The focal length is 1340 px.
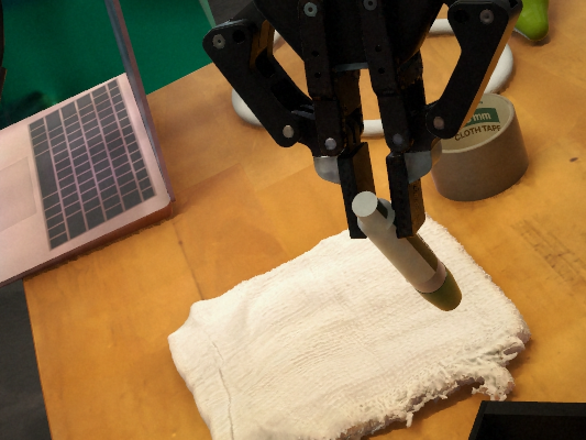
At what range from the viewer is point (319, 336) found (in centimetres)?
94.0

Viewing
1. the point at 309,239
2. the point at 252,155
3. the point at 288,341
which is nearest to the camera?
the point at 288,341

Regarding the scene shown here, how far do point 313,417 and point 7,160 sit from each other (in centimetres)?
62.9

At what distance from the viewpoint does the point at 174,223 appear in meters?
1.18

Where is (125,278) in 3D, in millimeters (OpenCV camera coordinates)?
(-141, 50, 1135)

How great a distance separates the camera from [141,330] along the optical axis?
1.06m

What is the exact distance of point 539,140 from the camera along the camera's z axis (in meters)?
1.07

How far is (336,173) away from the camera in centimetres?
56.6

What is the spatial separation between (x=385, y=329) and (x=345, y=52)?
1.344ft

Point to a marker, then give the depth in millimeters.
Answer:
(407, 256), 581 millimeters

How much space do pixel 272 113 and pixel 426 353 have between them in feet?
1.17

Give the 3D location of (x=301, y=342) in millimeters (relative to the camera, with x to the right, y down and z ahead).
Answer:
(6, 86, 941)

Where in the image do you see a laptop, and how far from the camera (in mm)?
(48,193), 1289 mm

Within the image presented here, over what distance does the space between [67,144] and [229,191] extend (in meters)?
0.25

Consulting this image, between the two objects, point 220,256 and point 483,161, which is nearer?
point 483,161

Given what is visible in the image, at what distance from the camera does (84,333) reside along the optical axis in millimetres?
1092

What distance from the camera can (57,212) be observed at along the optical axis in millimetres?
1250

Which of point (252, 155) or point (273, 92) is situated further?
point (252, 155)

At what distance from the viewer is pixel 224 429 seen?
2.938 ft
